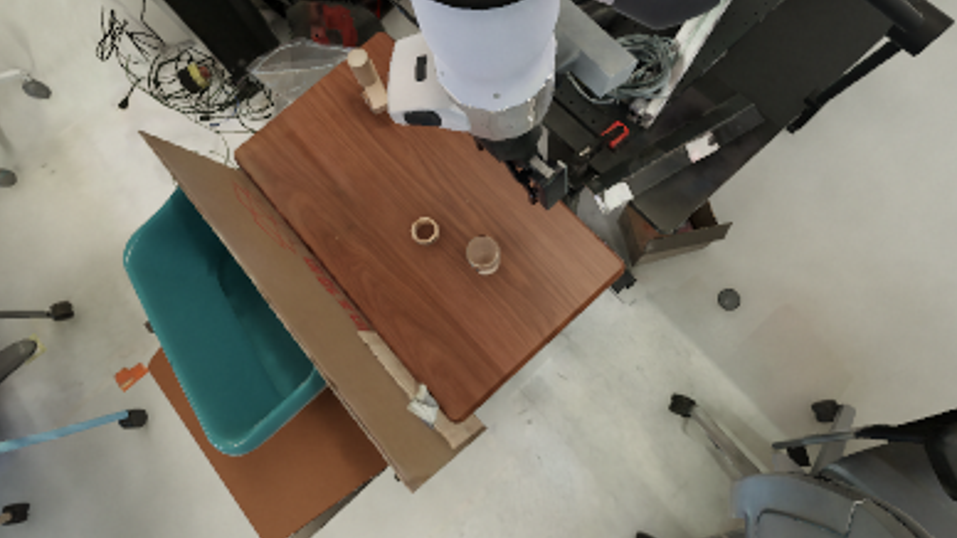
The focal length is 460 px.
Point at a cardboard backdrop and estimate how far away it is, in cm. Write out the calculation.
Position in the image: (331, 331)
Endpoints: (179, 145), (449, 461)
Size in the image = sqrt((449 - 179)**2 + (461 - 145)**2) = 416 px
True size ~ 60.7 cm
Depth = focal length * true size / size in the image = 460 * 60.7 / 416 = 67.1 cm
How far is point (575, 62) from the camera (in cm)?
38.1
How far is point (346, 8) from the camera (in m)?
1.589
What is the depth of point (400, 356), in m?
0.688
